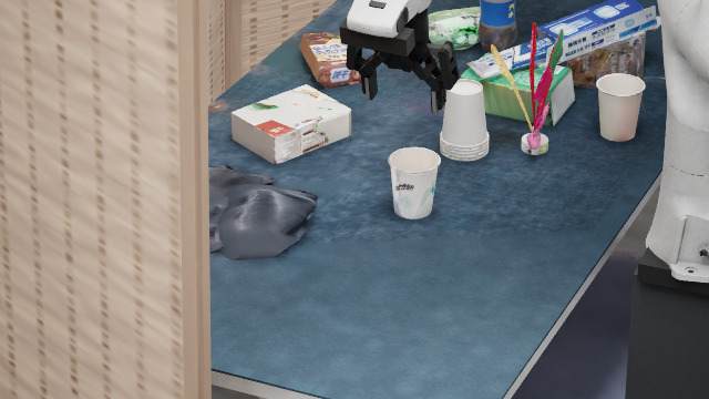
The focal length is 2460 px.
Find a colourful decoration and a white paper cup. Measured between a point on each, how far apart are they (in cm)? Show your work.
Colourful decoration: at (535, 142), depth ≈ 361.0 cm
White paper cup: at (411, 194), depth ≈ 344.9 cm
Gap in the image plane ≈ 20.1 cm
Depth gap = 361.0 - 344.9 = 16.1 cm
Straight-line distance = sqrt(gap in the image plane^2 + depth gap^2) = sqrt(20.1^2 + 16.1^2) = 25.8 cm
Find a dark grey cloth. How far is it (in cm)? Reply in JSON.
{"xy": [273, 216], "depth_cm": 342.6}
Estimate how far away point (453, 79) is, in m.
3.126
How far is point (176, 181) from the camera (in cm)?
265.6
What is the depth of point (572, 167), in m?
3.604
